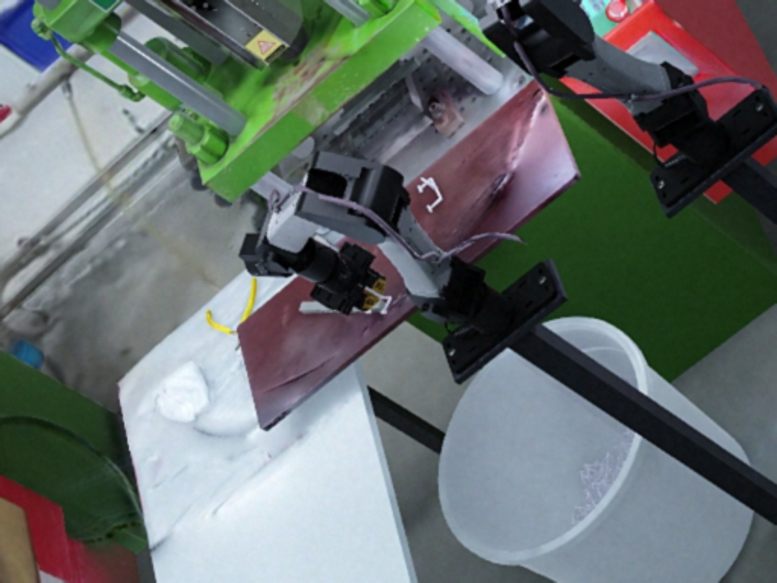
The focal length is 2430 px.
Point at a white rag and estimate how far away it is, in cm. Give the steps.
Pixel: (195, 397)
Edges: (164, 415), (206, 373)
Size in pixels = sqrt((206 - 164)**2 + (415 - 373)**2) = 59 px
Actual size ~ 10.2 cm
Depth = focal length * actual size / size in pixels = 2430 * 10.2 / 59 = 420.1 cm
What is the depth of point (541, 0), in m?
3.02
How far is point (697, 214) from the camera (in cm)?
402.0
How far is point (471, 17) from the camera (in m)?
3.67
